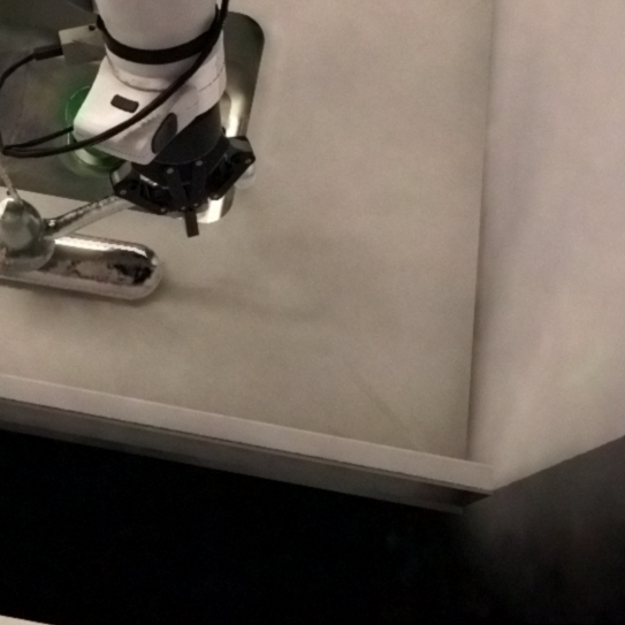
**Question:** What is the distance between the camera and the tap spout at pixel (69, 227)?
**Answer:** About 37.7 in

**Question:** what is distance of pixel (569, 147) to the camera
**Answer:** About 31.6 in

**Question:** Which is the more faraway one, pixel (188, 497) or pixel (218, 252)?
**Answer:** Pixel (188, 497)

**Question:** I want to know how far pixel (266, 196) is from the camera.
**Answer:** About 41.8 in

